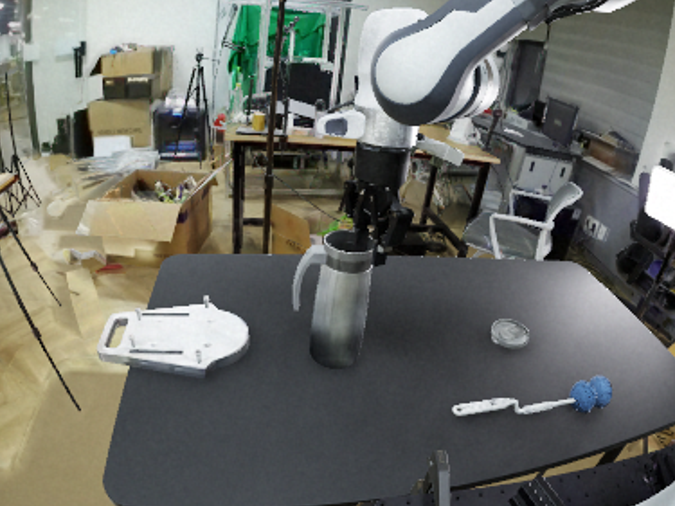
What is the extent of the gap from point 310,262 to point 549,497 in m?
0.470

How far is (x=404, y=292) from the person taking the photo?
3.200 feet

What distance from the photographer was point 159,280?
90.4cm

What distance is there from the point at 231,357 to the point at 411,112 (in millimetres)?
509

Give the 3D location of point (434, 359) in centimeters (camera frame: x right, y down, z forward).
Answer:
(18.8, 20.2, 77.5)

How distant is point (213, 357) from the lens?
678mm

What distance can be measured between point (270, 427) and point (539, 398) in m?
0.495

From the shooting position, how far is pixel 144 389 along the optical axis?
2.021ft

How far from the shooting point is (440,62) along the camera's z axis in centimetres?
34.7

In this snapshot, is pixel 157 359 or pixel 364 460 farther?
pixel 157 359

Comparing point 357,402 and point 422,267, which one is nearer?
point 357,402

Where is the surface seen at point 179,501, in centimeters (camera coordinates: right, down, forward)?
(-20.7, 32.1, 45.4)

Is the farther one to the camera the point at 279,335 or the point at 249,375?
the point at 279,335

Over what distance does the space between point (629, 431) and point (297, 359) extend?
66.4 cm

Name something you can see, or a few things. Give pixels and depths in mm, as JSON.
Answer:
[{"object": "silver metal flask", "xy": [341, 294], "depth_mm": 653}, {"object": "tumbler lid", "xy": [504, 326], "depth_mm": 878}]

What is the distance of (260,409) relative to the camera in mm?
619

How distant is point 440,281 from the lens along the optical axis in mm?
1040

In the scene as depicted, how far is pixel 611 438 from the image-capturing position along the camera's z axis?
61.0cm
